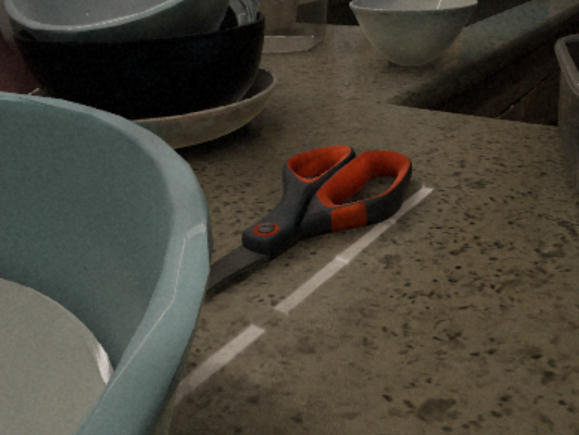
Question: i need the depth for the white bowl seen at x=396, y=35
Give it in centimetres. Roughly is fine.
Answer: 56

Question: Can you tell me whether the scissors seen at x=318, y=210 or the surface at x=436, y=395 is closer to the camera?
Answer: surface at x=436, y=395

Question: Next, the distance between the white bowl seen at x=396, y=35 and the surface at x=82, y=48. Give it in centimetres. Roughly is fine.
Answer: 31

Question: How far away from the viewer does the surface at x=318, y=352 sit in centimetres? Roughly is fine.
Answer: 20

Question: Which object, the surface at x=115, y=317 or the surface at x=58, y=232, has more distance to the camera?
Answer: surface at x=58, y=232

